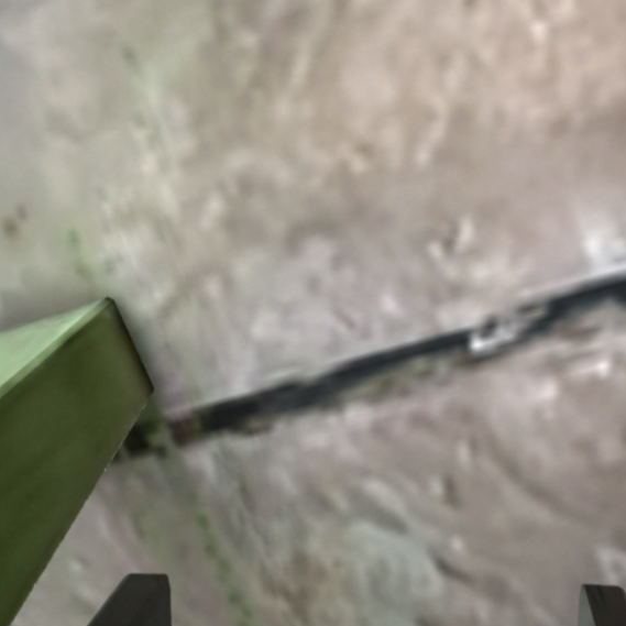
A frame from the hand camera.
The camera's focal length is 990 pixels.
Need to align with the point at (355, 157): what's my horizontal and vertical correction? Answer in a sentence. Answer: For a straight-on approach to the point at (355, 157), shift the end effector 14 mm left and 73 mm up.
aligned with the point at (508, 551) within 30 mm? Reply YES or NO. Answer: NO
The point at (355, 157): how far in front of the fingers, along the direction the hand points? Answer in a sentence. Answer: The forward offset of the point at (355, 157) from the gripper's fingertips along the gripper's pointing direction is 113 mm.
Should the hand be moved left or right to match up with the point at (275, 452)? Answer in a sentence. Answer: Relative to the gripper, the point at (275, 452) is on the left.
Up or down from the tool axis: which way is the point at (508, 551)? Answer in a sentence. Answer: For pointing at the point at (508, 551), the required vertical shift in the end effector's frame is down.
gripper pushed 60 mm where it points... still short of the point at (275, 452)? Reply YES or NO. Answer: YES
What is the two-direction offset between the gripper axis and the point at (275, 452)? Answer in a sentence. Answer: The sideways and vertical offset from the gripper's axis to the point at (275, 452) is 41 mm left and 15 mm down.
